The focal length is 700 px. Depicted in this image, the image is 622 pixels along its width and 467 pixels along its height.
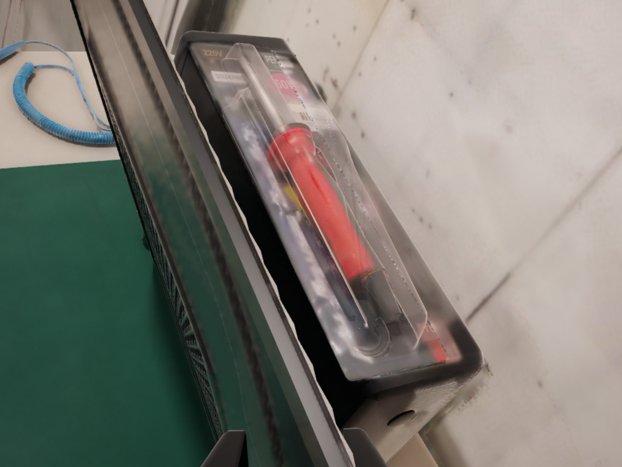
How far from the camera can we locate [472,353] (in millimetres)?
399

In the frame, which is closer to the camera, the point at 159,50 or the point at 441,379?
the point at 159,50

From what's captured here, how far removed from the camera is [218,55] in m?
0.50

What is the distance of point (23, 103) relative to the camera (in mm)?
595

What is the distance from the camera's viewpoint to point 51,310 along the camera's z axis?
48.2cm

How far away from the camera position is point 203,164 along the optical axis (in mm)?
84

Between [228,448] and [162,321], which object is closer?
[228,448]

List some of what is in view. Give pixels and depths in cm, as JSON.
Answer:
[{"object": "black vented panel", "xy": [261, 391], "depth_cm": 10.3}]

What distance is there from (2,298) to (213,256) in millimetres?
419

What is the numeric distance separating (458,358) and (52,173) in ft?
1.18

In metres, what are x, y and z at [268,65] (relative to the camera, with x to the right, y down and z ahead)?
(-0.031, -0.124, 0.515)

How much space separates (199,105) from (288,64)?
3.25 inches

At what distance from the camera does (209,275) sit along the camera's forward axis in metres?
0.12

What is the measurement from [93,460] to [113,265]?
15.4cm

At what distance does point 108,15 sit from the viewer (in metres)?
0.16

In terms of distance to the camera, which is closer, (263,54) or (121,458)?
(121,458)

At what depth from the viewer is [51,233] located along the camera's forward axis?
525 millimetres

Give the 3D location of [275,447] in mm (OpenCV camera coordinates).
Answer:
(-5, 33, 107)
